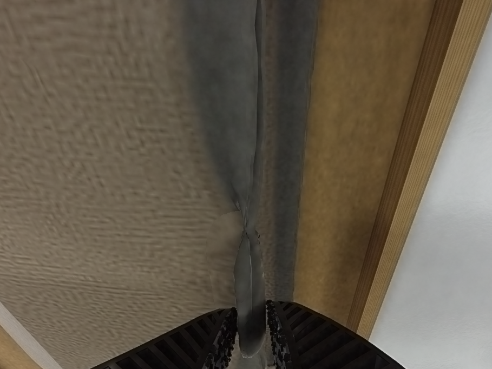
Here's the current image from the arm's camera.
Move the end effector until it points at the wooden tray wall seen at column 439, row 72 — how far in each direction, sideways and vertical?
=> 5.2 centimeters to the right, 5.3 centimeters up.
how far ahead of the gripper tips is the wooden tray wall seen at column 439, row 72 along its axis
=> Around 3.5 centimeters.
